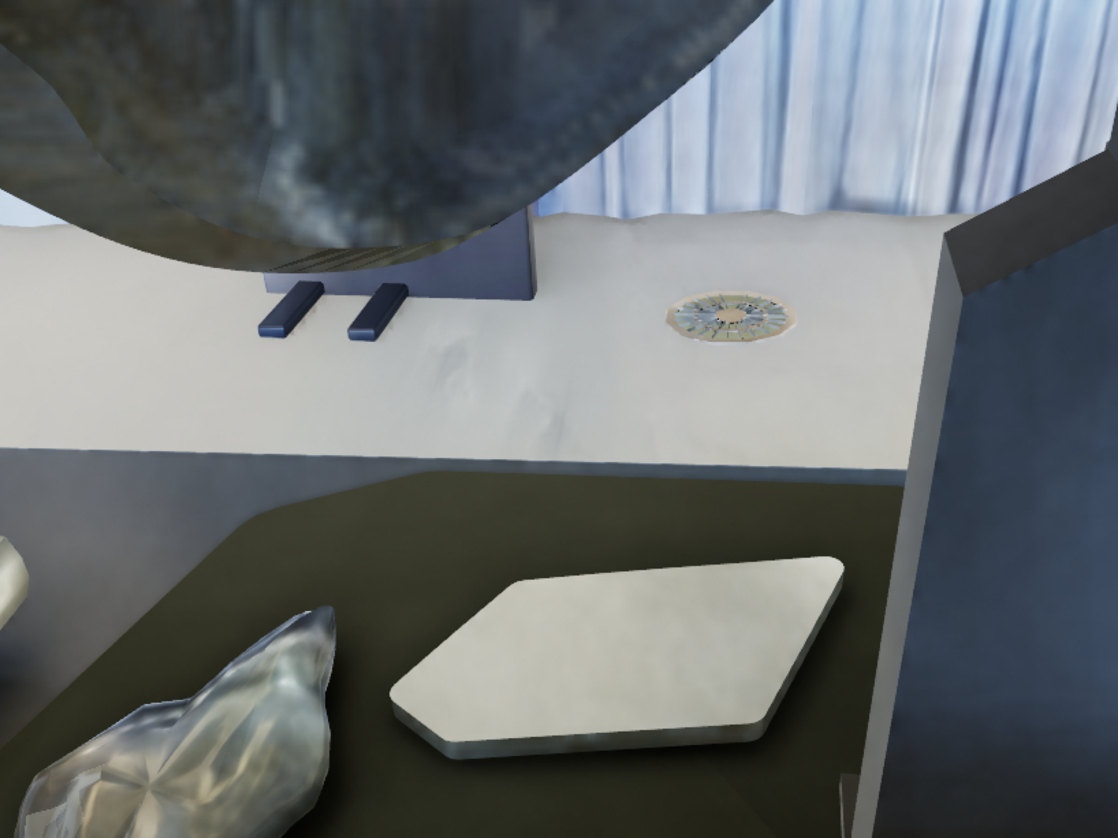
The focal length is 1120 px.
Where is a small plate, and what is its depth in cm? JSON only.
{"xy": [675, 667], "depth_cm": 17.9}
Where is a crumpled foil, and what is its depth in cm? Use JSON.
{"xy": [92, 837], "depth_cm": 14.5}
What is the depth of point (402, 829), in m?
0.160
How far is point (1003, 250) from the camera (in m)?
0.095
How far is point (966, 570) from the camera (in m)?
0.108
